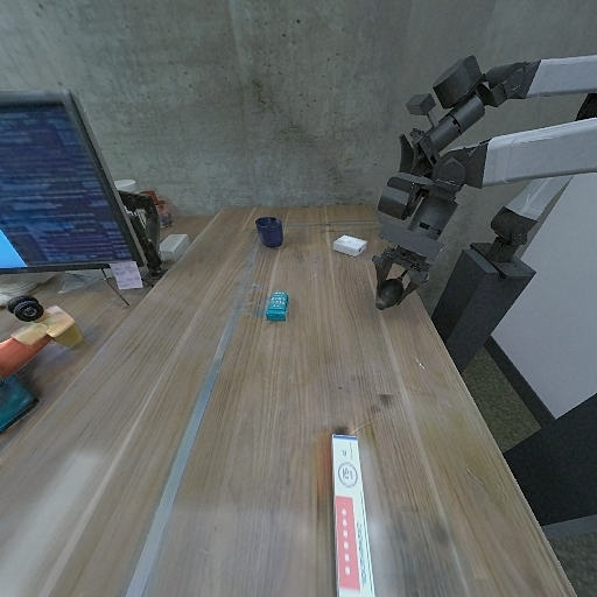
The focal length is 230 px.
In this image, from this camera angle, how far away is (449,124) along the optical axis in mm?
508

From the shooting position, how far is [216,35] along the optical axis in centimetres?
81.3

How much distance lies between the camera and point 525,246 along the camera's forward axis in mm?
1229

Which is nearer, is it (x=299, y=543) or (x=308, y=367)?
(x=299, y=543)

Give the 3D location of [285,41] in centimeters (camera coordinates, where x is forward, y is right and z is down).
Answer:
(81.2, -4.6, -88.9)

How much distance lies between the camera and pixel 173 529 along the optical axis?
28.9 cm

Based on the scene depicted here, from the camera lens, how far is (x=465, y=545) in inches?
10.67

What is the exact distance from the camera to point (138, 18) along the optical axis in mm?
797

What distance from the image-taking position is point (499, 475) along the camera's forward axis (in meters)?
0.320

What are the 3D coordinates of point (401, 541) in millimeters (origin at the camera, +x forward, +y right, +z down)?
(275, 121, 285)

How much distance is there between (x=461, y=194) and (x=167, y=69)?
51.66 inches

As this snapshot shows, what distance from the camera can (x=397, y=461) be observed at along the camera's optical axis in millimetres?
336

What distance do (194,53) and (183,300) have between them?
35.96 inches

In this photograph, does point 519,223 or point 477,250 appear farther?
point 477,250

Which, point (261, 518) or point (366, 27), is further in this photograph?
point (366, 27)

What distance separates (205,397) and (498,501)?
44.4 cm

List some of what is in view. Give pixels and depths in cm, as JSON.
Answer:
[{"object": "white box", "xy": [344, 244], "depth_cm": 77.0}, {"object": "toothpaste box", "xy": [344, 515], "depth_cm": 27.2}, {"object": "dark blue mug", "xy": [265, 224], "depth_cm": 85.7}, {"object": "toy aeroplane", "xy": [49, 328], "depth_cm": 50.5}, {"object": "black air blower", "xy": [386, 301], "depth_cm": 47.2}]

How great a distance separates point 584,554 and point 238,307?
148.2 centimetres
